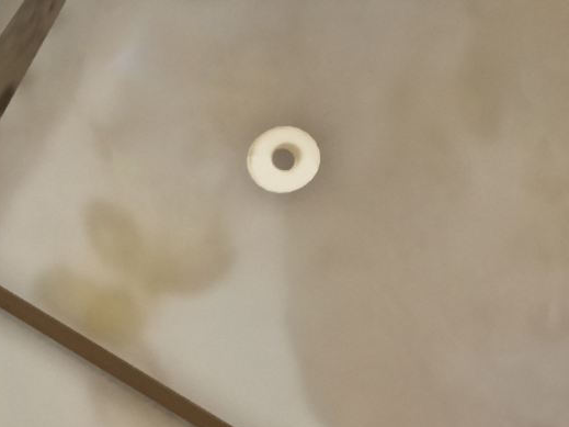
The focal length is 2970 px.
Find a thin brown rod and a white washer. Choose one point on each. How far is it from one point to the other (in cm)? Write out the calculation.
Thin brown rod: at (114, 363), depth ≈ 51.0 cm
White washer: at (293, 137), depth ≈ 52.5 cm
Offset across the image ≈ 5.1 cm
Depth offset = 52.5 − 51.0 = 1.5 cm
Straight-line distance = √(offset across the image² + depth offset²) = √(5.1² + 1.5²) = 5.3 cm
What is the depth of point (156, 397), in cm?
51.0
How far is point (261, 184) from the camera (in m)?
0.52
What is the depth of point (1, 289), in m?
0.51
